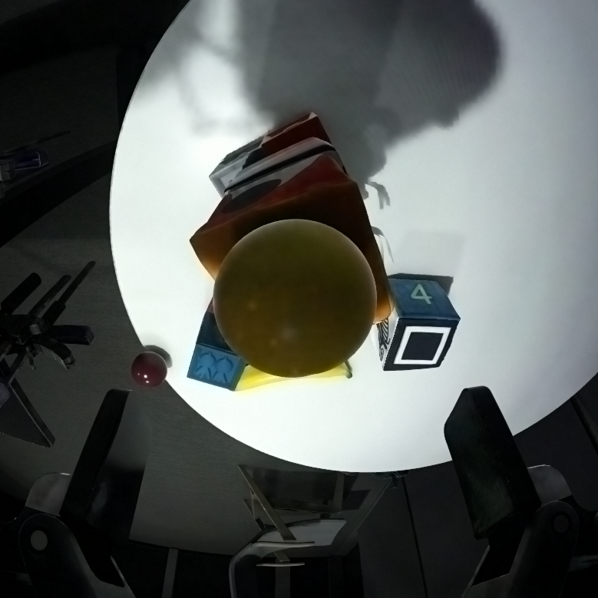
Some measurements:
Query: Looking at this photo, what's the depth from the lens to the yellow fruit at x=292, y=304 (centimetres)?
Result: 10.1 cm
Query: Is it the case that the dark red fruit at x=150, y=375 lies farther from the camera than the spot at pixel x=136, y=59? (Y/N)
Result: N
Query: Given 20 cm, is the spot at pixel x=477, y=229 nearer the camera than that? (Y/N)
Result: N
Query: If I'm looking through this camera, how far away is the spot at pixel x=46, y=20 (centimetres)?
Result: 63.6 cm
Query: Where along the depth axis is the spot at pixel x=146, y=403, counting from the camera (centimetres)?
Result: 170.4 cm
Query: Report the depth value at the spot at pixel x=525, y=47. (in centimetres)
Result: 24.4 cm
